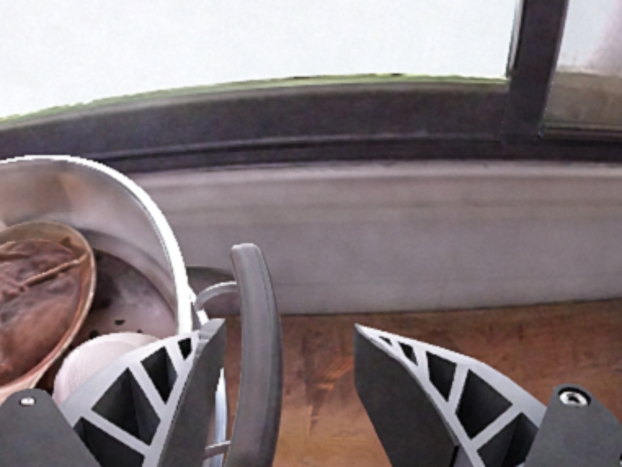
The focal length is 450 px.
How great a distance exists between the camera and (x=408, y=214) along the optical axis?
1.357 ft

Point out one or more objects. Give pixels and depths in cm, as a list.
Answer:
- brown wrinkled food (33, 304): 27.0 cm

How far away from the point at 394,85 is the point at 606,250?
0.33 meters

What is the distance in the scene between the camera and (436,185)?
0.39 meters

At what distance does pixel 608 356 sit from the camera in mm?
467

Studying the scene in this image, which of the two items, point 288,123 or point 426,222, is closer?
point 288,123

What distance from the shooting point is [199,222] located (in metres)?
0.43

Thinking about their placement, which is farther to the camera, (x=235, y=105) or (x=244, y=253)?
(x=235, y=105)

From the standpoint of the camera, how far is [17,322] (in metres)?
0.26

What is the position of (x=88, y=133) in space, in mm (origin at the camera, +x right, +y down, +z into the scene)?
(-201, -93, 368)

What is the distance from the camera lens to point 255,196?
0.40m

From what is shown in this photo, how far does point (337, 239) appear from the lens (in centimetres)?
44.0

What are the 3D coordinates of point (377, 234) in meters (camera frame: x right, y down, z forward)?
(0.065, 0.001, 0.434)

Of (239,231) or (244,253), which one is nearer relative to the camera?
(244,253)

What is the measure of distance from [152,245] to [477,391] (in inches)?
10.11

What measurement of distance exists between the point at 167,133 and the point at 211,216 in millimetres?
91

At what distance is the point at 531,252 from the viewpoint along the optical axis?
0.45 metres

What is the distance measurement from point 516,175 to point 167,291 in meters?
0.31
